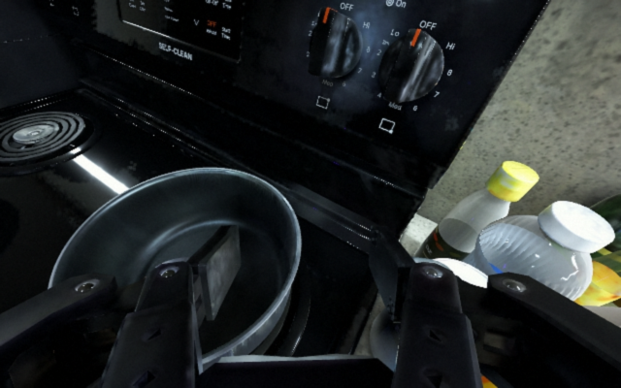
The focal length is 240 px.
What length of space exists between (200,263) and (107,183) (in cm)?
41.2

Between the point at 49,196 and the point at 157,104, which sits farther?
the point at 157,104

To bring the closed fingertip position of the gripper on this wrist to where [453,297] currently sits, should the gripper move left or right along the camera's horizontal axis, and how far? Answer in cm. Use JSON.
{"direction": "right", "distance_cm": 3.7}

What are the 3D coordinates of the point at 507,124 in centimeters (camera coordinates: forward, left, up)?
(30.5, -24.6, 8.6)

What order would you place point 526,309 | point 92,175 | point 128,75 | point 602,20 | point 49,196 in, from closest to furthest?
1. point 526,309
2. point 602,20
3. point 49,196
4. point 92,175
5. point 128,75

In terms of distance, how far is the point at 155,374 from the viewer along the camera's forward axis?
0.04 m

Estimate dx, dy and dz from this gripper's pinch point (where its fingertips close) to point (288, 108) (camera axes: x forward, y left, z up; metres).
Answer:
(0.165, 0.023, 0.123)

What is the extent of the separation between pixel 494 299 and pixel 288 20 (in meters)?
0.28

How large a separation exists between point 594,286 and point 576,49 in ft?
0.76

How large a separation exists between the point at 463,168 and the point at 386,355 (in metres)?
0.28

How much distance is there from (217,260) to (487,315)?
82mm

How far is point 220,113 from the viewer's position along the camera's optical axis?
15.11 inches

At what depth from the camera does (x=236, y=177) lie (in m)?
0.28

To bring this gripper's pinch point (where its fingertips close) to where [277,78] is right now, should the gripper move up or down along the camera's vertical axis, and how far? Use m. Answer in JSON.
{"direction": "up", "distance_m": 0.153}

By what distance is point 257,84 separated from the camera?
293 millimetres

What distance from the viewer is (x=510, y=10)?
0.17 metres

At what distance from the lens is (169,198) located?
0.28 m

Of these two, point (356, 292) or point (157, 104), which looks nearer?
point (356, 292)

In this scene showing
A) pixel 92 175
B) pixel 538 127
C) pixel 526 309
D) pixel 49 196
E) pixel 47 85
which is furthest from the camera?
pixel 47 85

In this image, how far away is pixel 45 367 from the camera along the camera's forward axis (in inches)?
2.25

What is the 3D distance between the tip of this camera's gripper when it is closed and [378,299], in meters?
0.27

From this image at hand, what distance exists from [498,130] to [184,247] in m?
0.42

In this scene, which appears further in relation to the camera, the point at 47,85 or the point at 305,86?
the point at 47,85

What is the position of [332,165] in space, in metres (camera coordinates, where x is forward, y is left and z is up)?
(0.325, -0.029, 0.038)

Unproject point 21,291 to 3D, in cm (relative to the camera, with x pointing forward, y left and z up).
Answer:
(26.4, 31.2, -10.5)

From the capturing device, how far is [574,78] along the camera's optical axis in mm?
252

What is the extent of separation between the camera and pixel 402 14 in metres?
0.20
